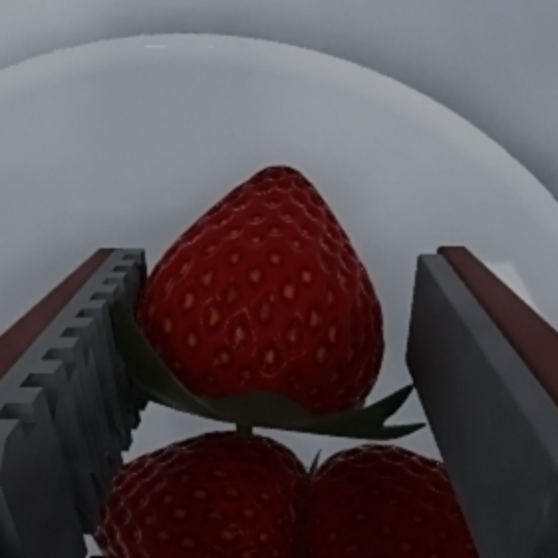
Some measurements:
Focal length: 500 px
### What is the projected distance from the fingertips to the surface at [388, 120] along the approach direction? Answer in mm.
14mm.

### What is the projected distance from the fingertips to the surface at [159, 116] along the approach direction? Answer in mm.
16mm.

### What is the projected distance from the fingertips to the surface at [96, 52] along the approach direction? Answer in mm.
17mm.

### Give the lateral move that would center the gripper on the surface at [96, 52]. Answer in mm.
28mm left.

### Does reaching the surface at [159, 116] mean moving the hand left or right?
Left.

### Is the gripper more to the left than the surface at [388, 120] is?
Yes.

